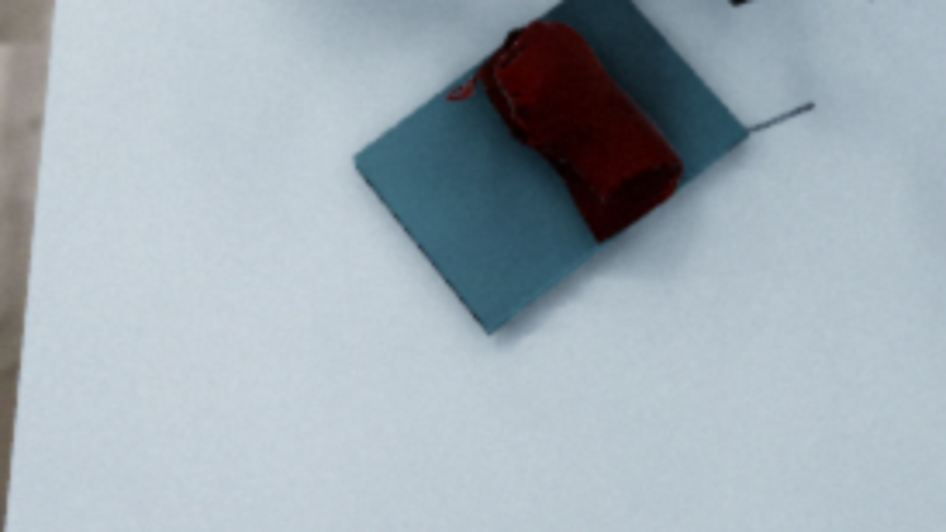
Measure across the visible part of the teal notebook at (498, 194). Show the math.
True size ≈ 15.1 cm
Edges: (424, 102), (565, 279)
Size in pixels = √((565 - 424)² + (279 - 102)²) = 226 px
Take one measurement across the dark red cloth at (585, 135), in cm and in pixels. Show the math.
True size ≈ 14.2 cm
Edges: (498, 51), (659, 205)
Size in pixels = √((659 - 498)² + (205 - 51)²) = 223 px
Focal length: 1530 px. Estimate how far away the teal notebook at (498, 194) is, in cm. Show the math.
Distance from the camera = focal length × true size / size in pixels = 1530 × 15.1 / 226 = 102.2 cm
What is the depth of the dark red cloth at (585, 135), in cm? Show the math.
Distance from the camera = focal length × true size / size in pixels = 1530 × 14.2 / 223 = 97.4 cm
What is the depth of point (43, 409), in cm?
99.4
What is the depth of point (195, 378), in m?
0.993
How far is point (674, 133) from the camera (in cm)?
100.8
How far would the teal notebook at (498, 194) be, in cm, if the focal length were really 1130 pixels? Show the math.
Distance from the camera = focal length × true size / size in pixels = 1130 × 15.1 / 226 = 75.5 cm
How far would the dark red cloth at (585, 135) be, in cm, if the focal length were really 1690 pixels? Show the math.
Distance from the camera = focal length × true size / size in pixels = 1690 × 14.2 / 223 = 107.6 cm
